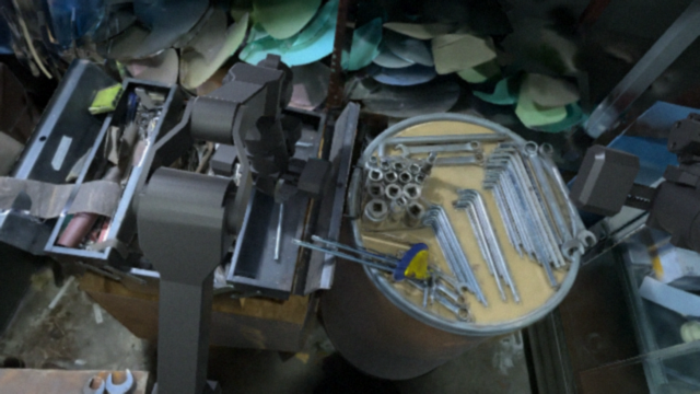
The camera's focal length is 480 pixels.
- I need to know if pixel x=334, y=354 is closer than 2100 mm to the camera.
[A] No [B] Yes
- B
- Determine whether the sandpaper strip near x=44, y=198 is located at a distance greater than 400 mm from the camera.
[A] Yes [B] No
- A
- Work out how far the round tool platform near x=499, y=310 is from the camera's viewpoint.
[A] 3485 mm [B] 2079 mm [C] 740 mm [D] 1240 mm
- C
